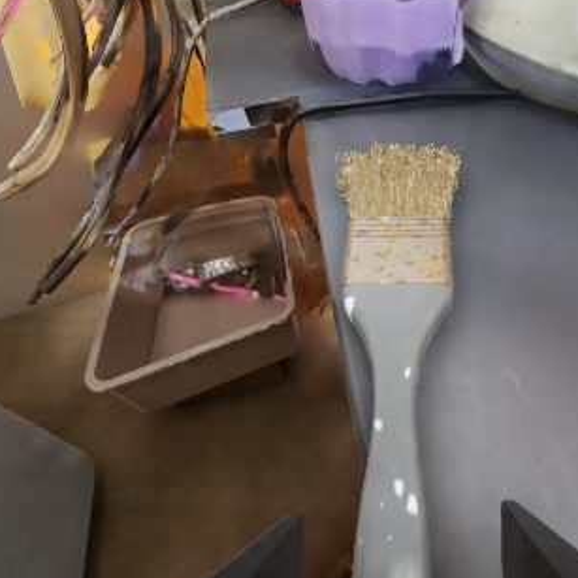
Q1. Guess how far the dark plastic box at (155, 324) is from the lens.
1) 64cm
2) 38cm
3) 108cm
A1. 1

Q2. Guess how far the spot at (537, 98) is from the lens.
1) 7cm
2) 12cm
3) 20cm
A2. 3

Q3. Guess how far the spot at (142, 309) is from the lens.
1) 35cm
2) 61cm
3) 20cm
A3. 2

Q4. Guess how far the brown bristle brush at (392, 298) is from the lens.
1) 14cm
2) 3cm
3) 6cm
4) 1cm
A4. 1

Q5. Guess how far the small purple jar at (347, 4) is from the lens.
1) 20cm
2) 14cm
A5. 1

Q6. Guess how far the spot at (371, 528) is from the lens.
1) 37cm
2) 66cm
3) 21cm
4) 11cm
A6. 4

